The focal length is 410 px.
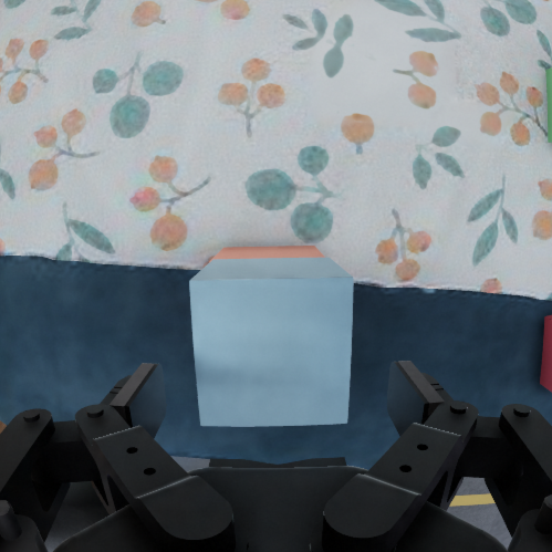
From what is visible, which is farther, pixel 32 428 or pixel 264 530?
pixel 32 428

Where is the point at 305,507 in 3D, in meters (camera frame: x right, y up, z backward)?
(0.006, -0.044, -0.068)

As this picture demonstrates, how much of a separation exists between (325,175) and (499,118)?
0.531 feet

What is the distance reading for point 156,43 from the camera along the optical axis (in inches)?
10.89

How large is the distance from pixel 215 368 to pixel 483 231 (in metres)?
0.252

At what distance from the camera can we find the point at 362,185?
0.980ft

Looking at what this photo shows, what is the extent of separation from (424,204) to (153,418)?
25.7 cm

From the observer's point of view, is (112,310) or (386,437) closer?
(112,310)

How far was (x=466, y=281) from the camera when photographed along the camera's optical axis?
0.313 metres

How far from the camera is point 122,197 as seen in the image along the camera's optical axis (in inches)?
11.73

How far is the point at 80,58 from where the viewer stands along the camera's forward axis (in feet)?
0.906

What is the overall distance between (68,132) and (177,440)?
28.3cm

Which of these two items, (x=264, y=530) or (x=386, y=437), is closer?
(x=264, y=530)

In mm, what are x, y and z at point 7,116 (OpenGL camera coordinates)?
(-236, 141, -283)

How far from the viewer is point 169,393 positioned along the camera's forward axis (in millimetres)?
328

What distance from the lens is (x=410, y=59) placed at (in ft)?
0.921

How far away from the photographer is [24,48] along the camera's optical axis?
0.272 metres
